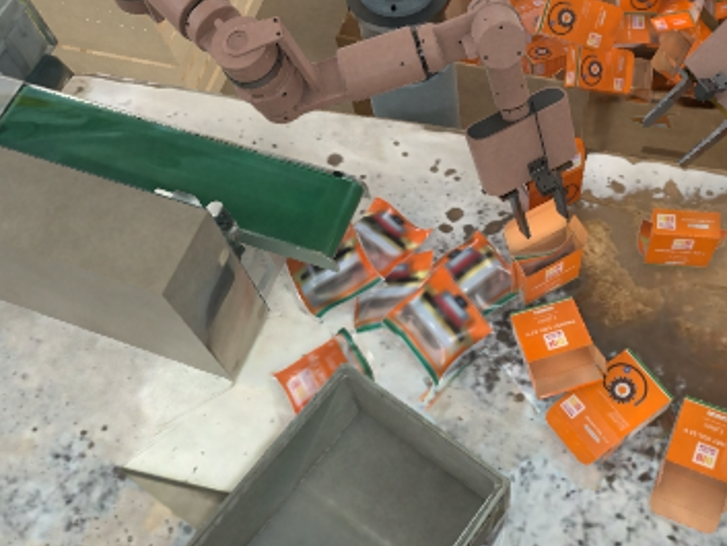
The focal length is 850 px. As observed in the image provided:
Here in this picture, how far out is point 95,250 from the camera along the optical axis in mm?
1150

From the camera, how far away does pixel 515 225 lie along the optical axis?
1.283 meters

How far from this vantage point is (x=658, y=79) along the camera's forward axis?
7.058 ft

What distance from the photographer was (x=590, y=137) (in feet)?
7.376

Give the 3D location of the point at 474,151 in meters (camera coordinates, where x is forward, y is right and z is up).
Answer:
(1.129, 0.150, 0.163)

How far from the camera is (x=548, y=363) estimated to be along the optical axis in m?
1.297

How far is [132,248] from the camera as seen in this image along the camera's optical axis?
114.3 centimetres

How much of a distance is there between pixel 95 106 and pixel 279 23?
0.661m

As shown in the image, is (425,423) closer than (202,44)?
No

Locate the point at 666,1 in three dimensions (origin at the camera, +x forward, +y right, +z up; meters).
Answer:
(2.049, 0.754, 0.680)

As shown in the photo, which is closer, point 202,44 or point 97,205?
point 202,44

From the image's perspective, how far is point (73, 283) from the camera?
1.228 m

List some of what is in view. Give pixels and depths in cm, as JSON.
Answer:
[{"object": "open orange box", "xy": [695, 456], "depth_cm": 117.8}, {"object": "grey machine housing", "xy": [132, 202], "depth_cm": 117.6}]

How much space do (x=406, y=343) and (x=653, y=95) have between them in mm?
1096

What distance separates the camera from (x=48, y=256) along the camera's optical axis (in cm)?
115.6

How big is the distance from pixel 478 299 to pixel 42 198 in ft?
2.128

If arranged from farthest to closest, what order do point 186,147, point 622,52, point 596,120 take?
point 596,120
point 622,52
point 186,147

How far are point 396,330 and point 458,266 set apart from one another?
0.475ft
